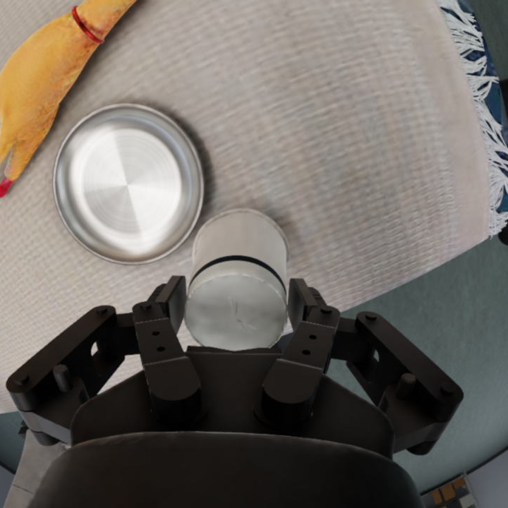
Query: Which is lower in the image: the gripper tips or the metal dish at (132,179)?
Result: The gripper tips.
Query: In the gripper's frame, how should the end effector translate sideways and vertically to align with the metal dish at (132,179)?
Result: Left by 3.5 in, then up by 2.6 in.
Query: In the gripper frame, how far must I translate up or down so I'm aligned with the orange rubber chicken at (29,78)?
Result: Up by 5.9 in.
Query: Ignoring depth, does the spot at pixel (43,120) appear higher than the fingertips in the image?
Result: Yes.
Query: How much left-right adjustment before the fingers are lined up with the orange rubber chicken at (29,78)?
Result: Left by 5.8 in.
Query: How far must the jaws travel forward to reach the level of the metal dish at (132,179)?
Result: Roughly 3.5 in.
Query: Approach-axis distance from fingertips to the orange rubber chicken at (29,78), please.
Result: Roughly 0.8 in.
